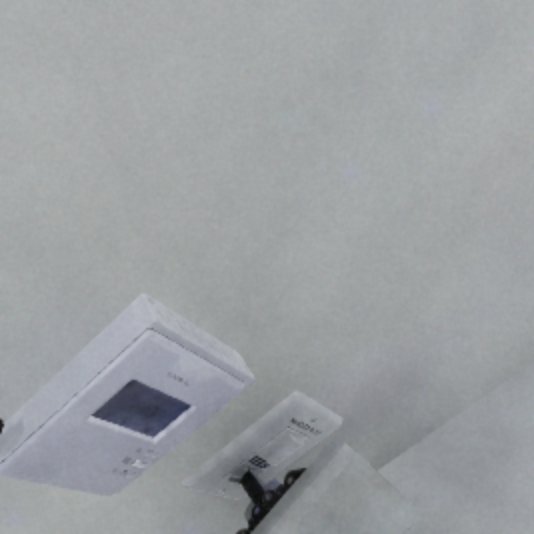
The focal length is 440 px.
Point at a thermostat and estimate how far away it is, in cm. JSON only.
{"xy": [107, 397], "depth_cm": 21.0}
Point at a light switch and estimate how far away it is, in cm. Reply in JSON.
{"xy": [313, 425], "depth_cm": 34.0}
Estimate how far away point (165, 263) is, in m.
0.204
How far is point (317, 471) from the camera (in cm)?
16.4
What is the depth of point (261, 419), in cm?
31.8
